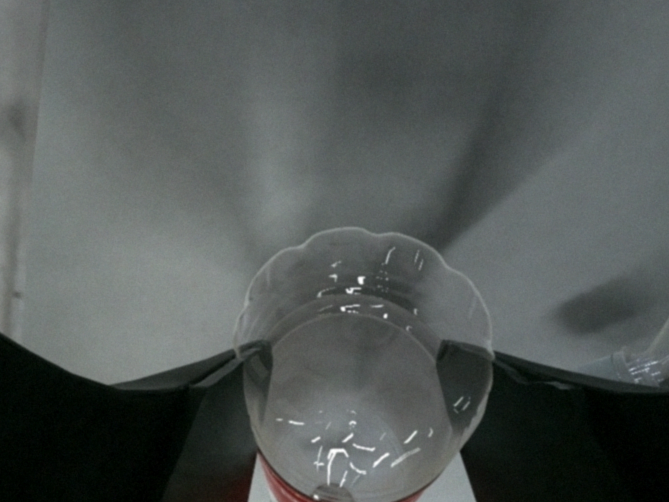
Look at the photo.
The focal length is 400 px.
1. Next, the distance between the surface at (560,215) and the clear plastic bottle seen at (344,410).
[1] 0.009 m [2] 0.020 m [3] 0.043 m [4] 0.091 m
4
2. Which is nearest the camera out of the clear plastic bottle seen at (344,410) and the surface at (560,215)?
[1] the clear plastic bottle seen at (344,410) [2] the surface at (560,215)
1
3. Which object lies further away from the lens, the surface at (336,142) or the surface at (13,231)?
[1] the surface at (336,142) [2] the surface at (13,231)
2
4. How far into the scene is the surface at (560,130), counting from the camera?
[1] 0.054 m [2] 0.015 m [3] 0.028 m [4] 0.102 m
4
